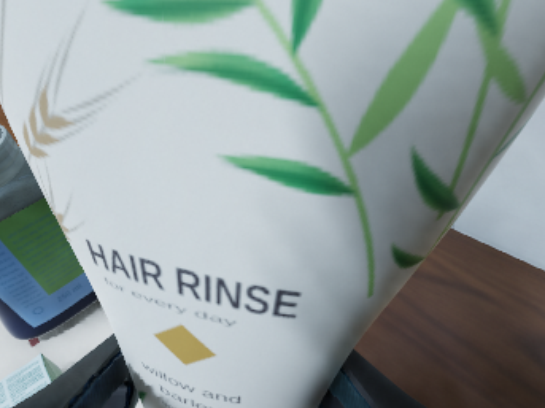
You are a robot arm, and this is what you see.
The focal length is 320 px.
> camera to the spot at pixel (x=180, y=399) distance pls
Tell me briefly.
6.0 cm or so.
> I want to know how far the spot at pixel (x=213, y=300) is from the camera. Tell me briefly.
Around 4.4 cm.
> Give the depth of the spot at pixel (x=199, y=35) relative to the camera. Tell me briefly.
Depth: 2.9 cm.
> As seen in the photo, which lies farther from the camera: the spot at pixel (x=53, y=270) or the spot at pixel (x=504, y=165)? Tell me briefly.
The spot at pixel (x=504, y=165) is farther.
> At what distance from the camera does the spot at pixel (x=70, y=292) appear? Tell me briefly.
About 17.5 cm from the camera.
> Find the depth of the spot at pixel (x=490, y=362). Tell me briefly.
I'd say 28.7 cm.
